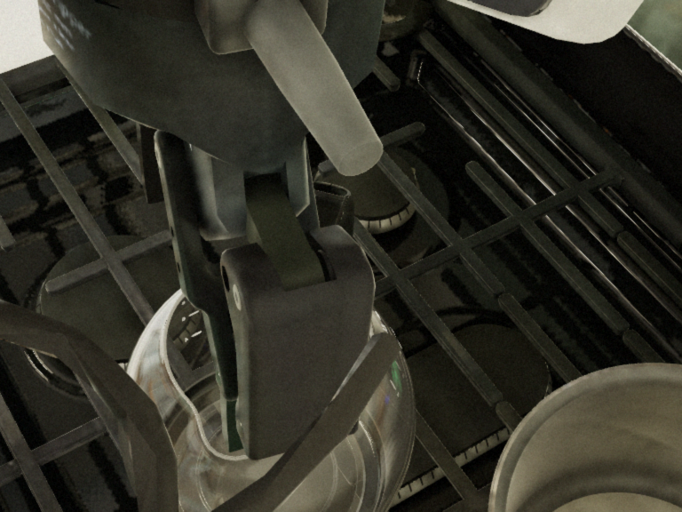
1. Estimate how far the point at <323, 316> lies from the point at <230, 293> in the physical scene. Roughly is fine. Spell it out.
Two centimetres
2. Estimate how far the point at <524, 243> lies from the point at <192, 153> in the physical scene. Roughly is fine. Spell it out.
Fifty-nine centimetres
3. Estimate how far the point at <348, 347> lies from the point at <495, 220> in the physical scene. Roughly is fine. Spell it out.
Sixty centimetres
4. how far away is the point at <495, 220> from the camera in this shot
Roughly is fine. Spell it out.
Eighty-two centimetres
